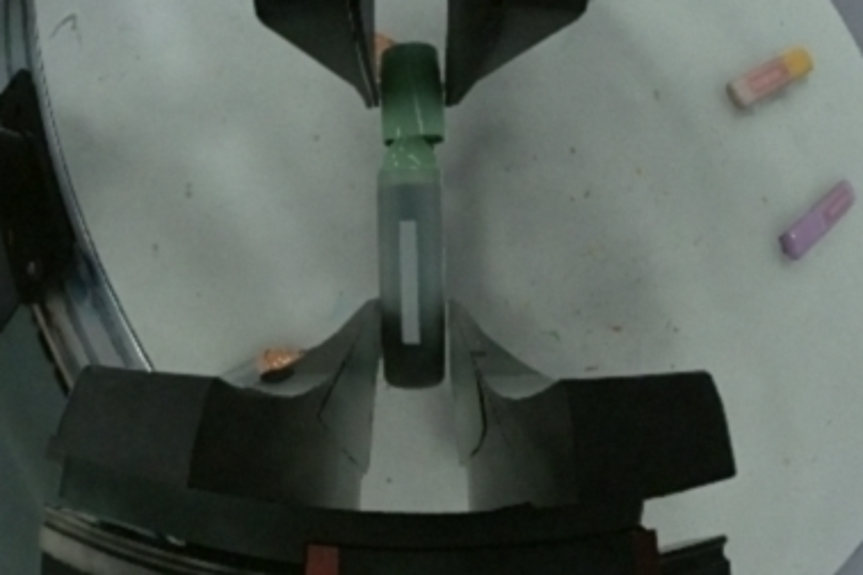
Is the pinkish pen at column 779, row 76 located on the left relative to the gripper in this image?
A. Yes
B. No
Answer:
B
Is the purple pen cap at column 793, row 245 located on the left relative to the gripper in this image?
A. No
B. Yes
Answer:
A
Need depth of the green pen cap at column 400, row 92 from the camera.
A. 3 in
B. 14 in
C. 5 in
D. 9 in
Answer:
C
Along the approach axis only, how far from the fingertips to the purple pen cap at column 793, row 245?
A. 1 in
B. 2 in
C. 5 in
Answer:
B
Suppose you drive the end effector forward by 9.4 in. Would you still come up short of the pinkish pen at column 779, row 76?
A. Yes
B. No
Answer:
B
